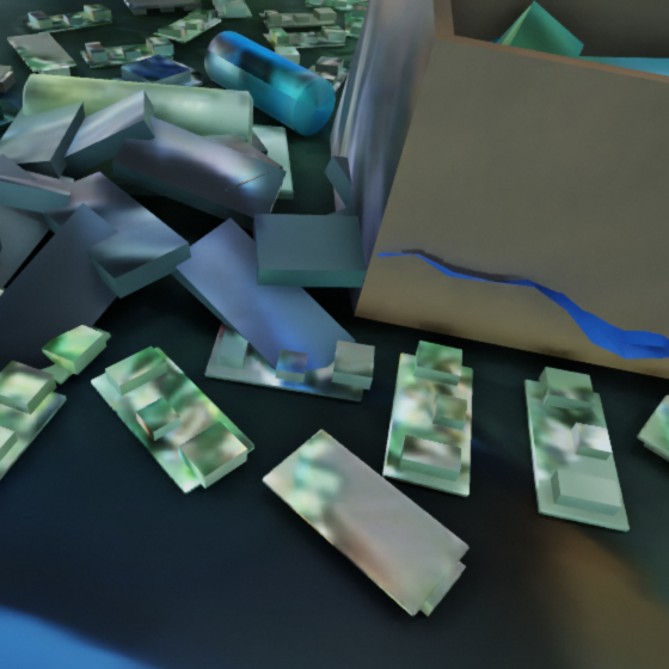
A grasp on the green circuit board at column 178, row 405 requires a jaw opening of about 0.6 inches.
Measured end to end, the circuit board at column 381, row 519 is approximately 1.3 inches.
